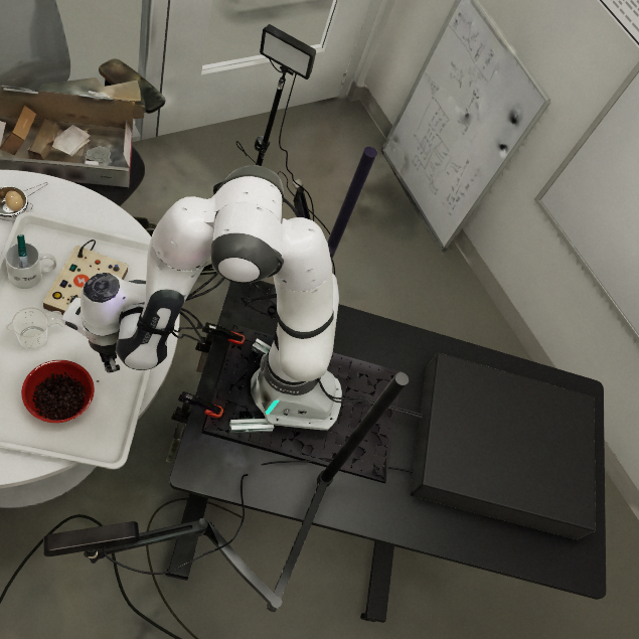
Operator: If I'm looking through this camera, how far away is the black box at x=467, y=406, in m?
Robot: 1.94 metres.
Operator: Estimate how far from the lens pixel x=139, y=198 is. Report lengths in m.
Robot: 3.14 metres.
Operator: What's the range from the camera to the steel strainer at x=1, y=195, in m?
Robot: 2.14 metres.
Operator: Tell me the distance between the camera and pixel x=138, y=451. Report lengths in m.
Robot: 2.65 metres.
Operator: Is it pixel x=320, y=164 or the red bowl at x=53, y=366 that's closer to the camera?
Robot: The red bowl at x=53, y=366.
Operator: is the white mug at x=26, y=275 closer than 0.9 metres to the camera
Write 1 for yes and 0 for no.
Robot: 0
